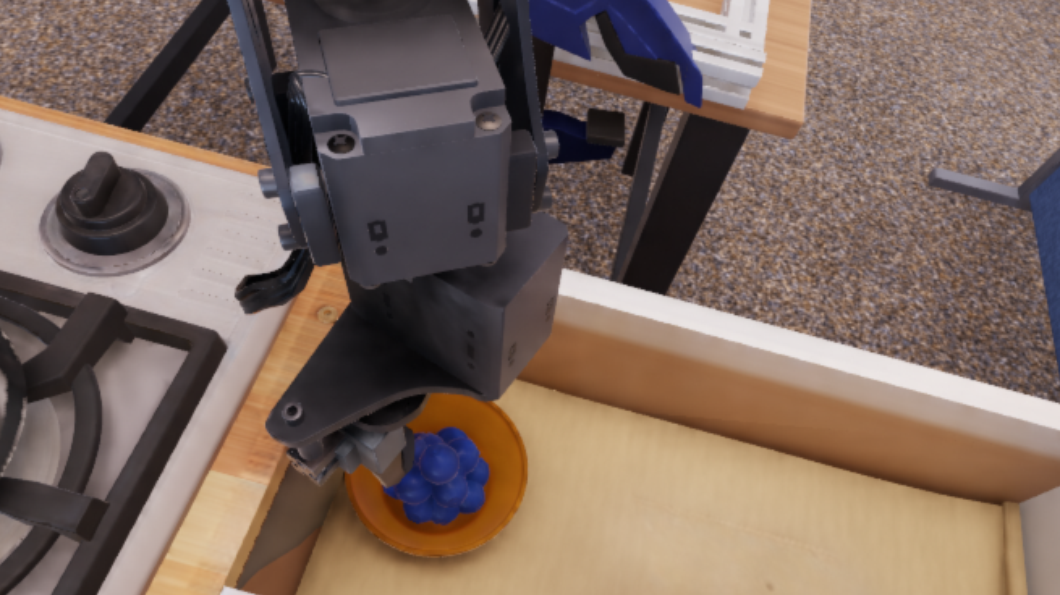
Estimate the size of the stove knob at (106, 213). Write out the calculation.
Actual size ≈ 3.5 cm
Edges: (75, 247), (143, 174)
Apparent size = √((143 - 75)² + (247 - 174)²) = 100 px
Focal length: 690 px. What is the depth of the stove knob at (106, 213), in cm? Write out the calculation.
Distance = focal length × actual size / apparent size = 690 × 3.5 / 100 = 24.1 cm
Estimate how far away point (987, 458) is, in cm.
31.3
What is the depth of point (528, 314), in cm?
15.4
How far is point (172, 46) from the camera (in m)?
0.839
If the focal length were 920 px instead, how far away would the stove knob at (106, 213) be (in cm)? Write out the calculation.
Distance = focal length × actual size / apparent size = 920 × 3.5 / 100 = 32.2 cm
